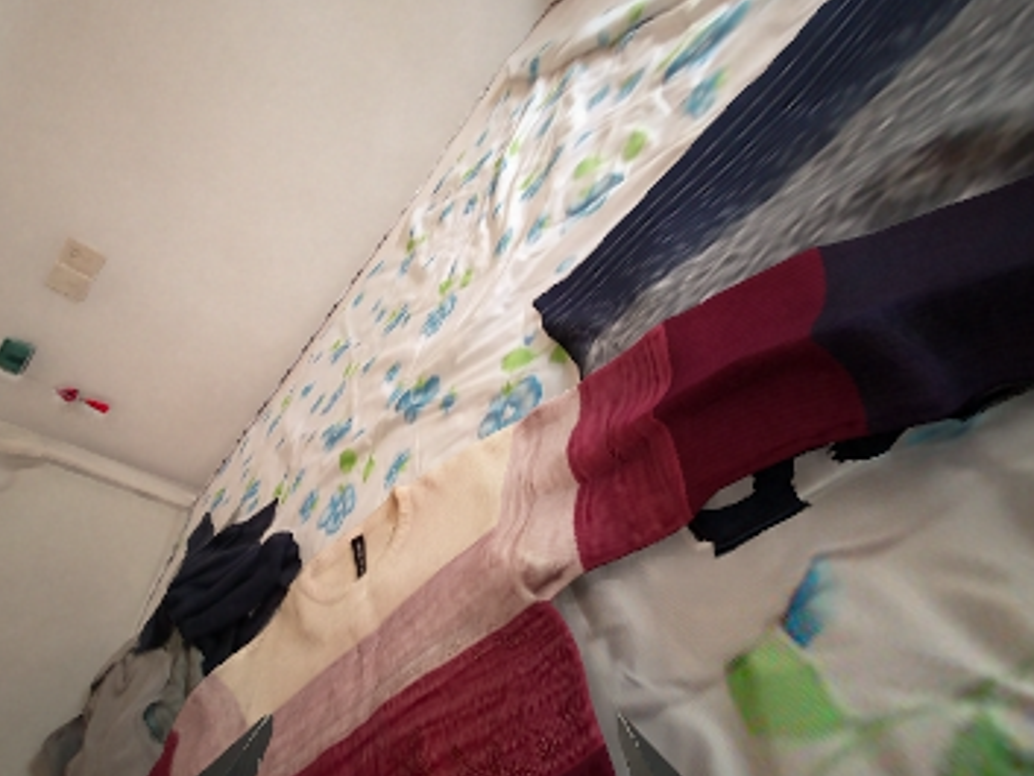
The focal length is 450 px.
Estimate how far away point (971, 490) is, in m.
0.19
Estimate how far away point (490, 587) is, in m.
0.35
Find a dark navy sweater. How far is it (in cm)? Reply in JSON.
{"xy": [209, 595], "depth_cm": 74.9}
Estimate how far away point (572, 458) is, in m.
0.34
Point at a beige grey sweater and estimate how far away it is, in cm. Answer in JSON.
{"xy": [133, 683], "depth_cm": 87.1}
